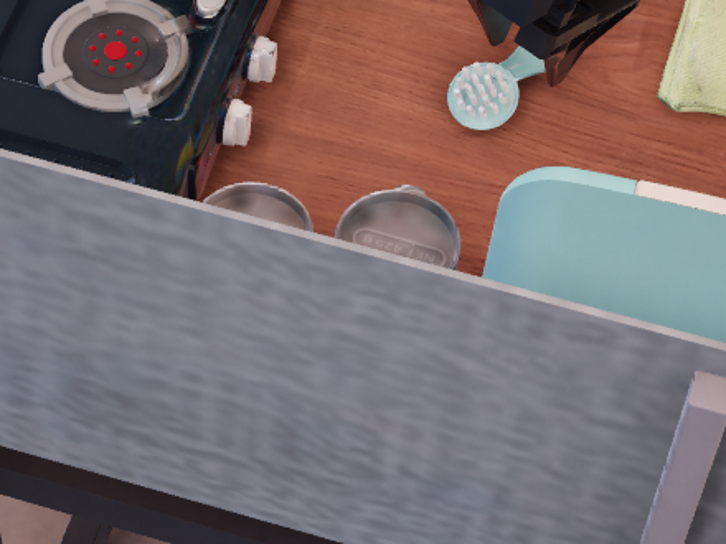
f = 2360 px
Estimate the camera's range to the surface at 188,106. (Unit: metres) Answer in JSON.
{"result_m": 1.31}

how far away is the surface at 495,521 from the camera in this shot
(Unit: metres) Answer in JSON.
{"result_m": 1.25}

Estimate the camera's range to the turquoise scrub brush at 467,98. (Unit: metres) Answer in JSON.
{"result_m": 1.36}

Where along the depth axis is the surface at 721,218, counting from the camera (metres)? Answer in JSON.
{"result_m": 1.15}

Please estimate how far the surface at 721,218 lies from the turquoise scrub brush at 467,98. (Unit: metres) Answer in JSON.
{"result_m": 0.25}

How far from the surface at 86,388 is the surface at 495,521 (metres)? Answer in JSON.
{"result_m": 0.23}

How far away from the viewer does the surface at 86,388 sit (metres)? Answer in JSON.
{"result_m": 1.26}

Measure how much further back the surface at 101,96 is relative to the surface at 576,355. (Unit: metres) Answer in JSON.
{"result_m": 0.21}

